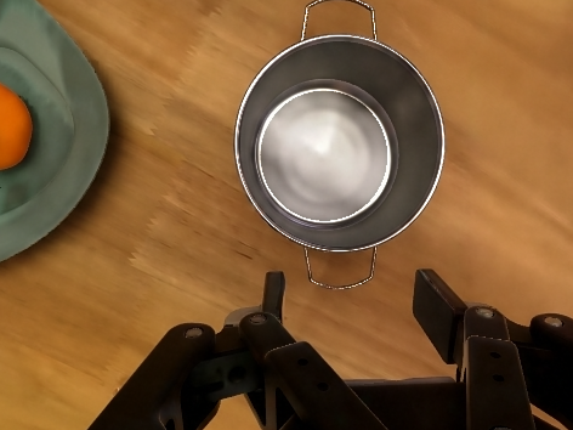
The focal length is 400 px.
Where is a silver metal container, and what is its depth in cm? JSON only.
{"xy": [350, 175], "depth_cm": 24.5}
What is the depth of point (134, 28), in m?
0.23
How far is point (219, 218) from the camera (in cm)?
24.4
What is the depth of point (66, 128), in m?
0.23
